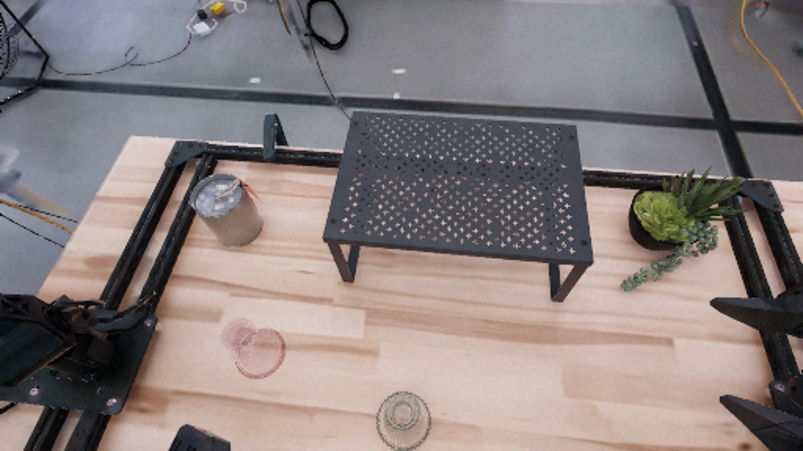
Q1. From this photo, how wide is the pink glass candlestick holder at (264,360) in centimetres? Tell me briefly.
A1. The pink glass candlestick holder at (264,360): about 6.0 cm.

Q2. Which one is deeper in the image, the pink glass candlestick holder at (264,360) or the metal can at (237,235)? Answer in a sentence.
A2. The farther one is the metal can.

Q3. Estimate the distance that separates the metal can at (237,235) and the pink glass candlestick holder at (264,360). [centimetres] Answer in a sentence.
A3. It comes to 20.0 cm.

